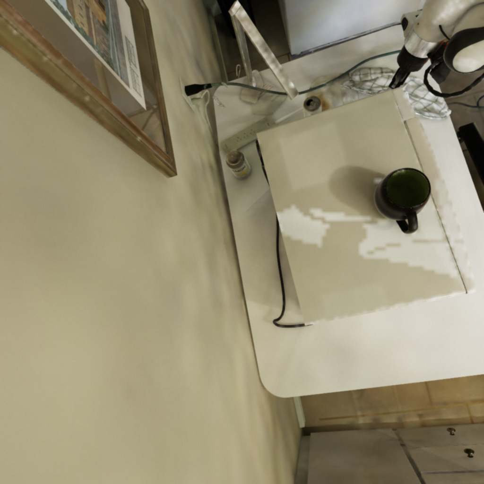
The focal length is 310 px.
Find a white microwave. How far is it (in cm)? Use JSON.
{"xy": [306, 154], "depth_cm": 80.6}
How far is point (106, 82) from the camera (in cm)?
49.1
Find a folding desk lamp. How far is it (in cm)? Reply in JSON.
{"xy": [240, 21], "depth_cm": 86.6}
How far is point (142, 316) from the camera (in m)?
0.470
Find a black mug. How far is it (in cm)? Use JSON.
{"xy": [395, 195], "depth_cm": 73.2}
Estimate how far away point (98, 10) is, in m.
0.524
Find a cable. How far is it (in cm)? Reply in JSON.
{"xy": [352, 69], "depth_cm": 113.0}
